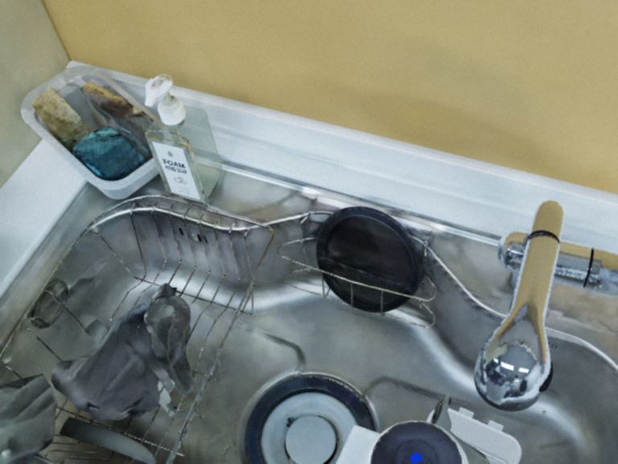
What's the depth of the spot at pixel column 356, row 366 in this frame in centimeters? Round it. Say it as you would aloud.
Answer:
one hundred four centimetres
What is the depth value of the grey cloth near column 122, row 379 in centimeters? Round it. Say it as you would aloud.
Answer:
ninety-three centimetres
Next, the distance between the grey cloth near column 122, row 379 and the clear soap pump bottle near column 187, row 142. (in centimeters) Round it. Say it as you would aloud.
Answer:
thirty-three centimetres
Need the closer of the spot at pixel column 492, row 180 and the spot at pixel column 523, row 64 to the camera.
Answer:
the spot at pixel column 523, row 64
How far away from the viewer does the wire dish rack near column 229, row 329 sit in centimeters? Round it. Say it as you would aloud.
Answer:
eighty-eight centimetres
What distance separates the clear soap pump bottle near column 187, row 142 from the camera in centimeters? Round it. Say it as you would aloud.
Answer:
eighty-nine centimetres
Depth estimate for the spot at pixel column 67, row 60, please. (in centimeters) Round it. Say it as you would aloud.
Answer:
one hundred eleven centimetres
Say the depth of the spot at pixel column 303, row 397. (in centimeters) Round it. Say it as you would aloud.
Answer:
one hundred four centimetres
